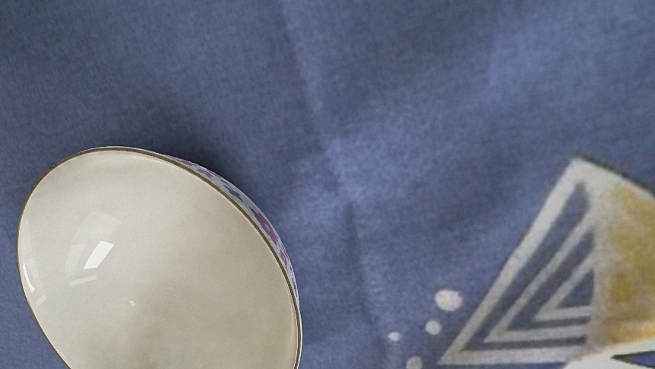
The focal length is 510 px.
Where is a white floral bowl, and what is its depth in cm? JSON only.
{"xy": [181, 265], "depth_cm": 17.6}
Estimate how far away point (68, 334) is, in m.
0.17
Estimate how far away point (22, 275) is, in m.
0.16
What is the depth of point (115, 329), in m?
0.18
